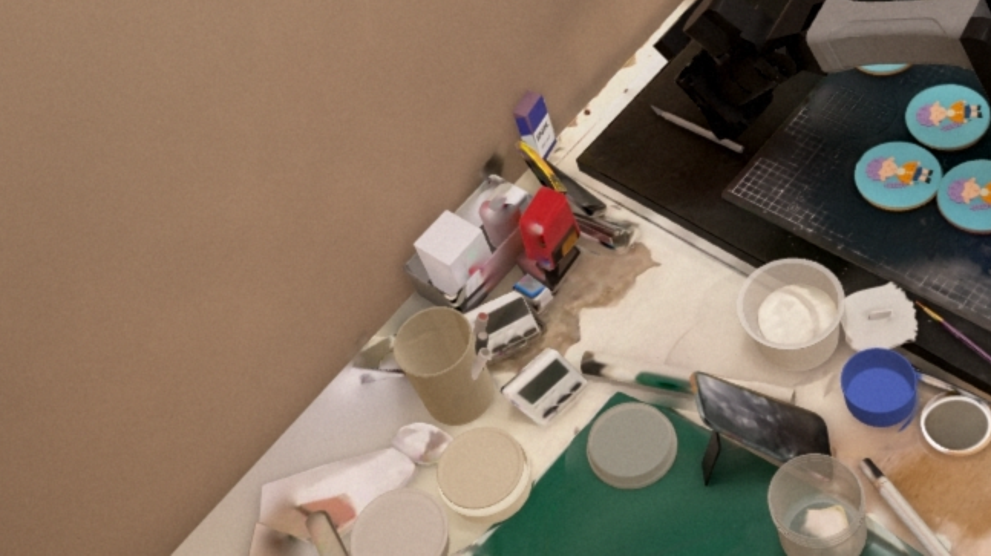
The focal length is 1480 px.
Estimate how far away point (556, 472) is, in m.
1.60
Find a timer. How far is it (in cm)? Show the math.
Pixel: (532, 388)
Opposite edges: (521, 410), (568, 363)
Size in the image = √((568 - 521)² + (410 - 363)²) = 66 px
Real size ≈ 7.4 cm
Distance from the camera = focal length × real size / size in the image = 1480 × 7.4 / 66 = 165.9 cm
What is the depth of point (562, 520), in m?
1.56
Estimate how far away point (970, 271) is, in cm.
161.5
